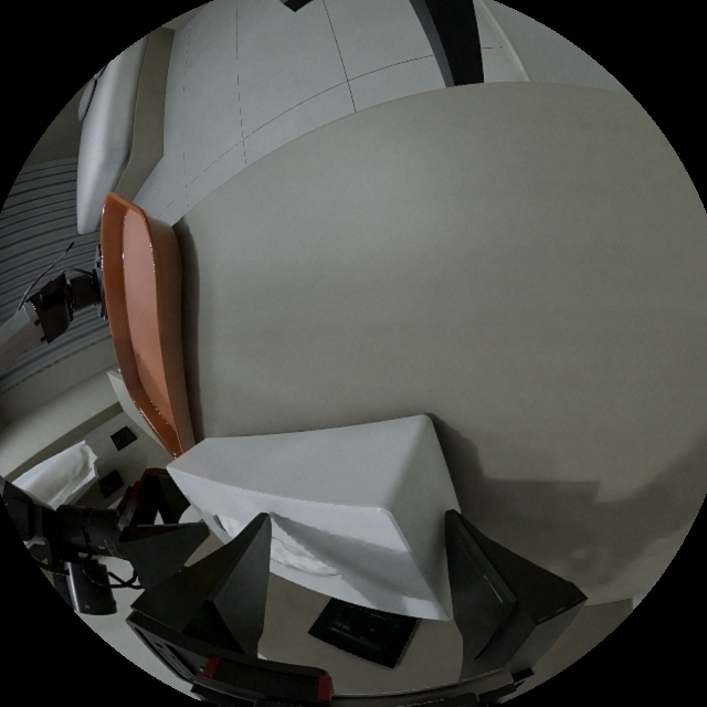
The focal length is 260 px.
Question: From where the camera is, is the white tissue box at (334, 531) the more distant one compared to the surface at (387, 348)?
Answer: No.

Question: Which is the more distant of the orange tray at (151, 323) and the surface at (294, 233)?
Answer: The orange tray at (151, 323).

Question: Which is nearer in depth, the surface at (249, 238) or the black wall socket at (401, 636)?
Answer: The surface at (249, 238).

